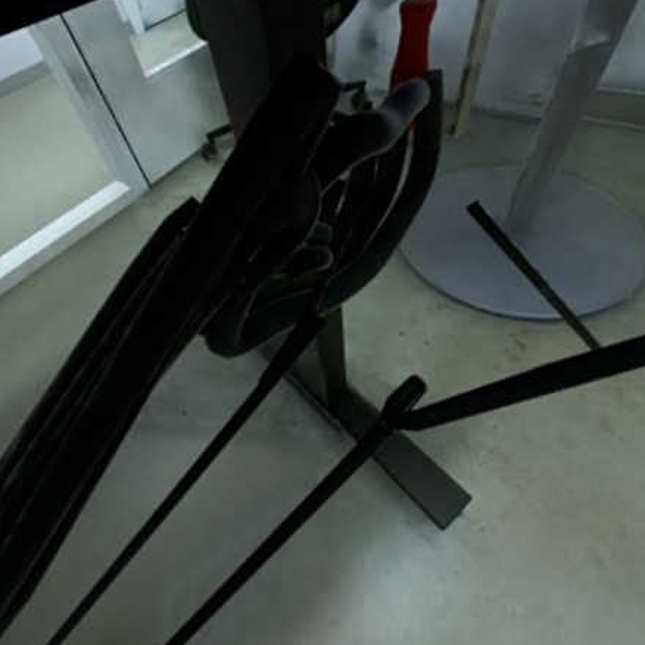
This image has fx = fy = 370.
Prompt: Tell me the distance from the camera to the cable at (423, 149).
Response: 22.5 cm

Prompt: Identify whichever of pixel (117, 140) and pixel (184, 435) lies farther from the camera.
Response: pixel (117, 140)

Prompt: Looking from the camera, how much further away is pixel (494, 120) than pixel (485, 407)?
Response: 134.3 cm

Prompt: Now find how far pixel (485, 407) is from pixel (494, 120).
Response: 165.5 cm

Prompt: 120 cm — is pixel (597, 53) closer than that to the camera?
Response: yes

